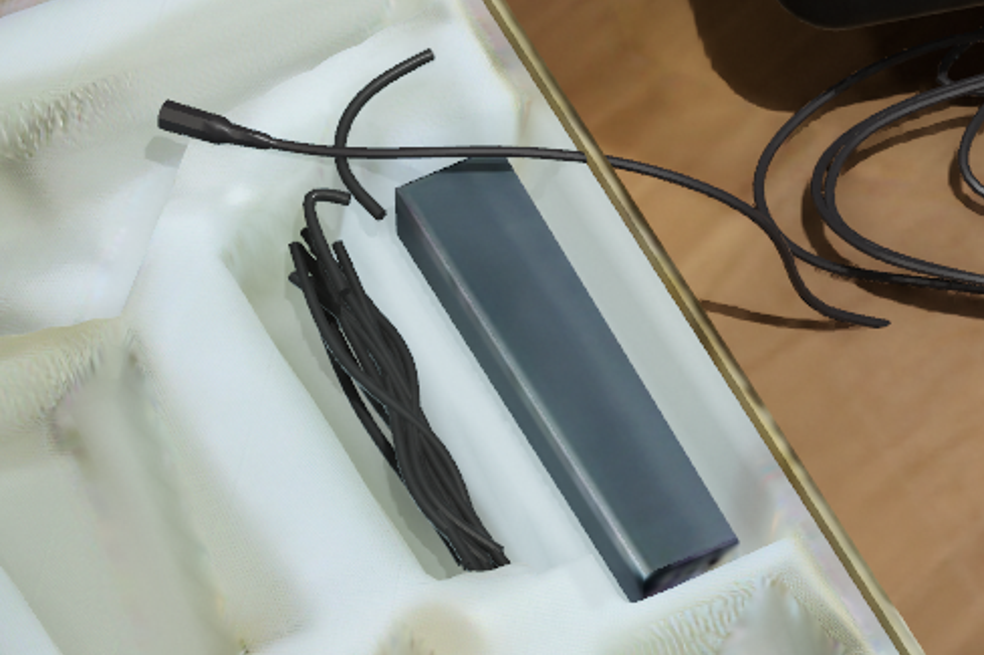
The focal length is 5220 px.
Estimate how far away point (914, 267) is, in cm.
172.2
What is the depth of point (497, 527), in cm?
161.4
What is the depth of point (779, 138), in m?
1.778
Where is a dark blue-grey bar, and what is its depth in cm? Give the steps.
Pixel: (553, 355)
Edges: (508, 409), (618, 342)
Apparent span = sqrt((618 - 508)**2 + (409 - 342)**2) = 129 px
Actual span ~ 4.2 cm
Depth = focal length * actual span / apparent span = 5220 * 4.2 / 129 = 170.0 cm
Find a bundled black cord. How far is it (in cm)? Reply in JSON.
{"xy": [351, 313], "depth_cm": 164.5}
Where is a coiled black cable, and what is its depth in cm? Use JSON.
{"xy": [843, 148], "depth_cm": 175.6}
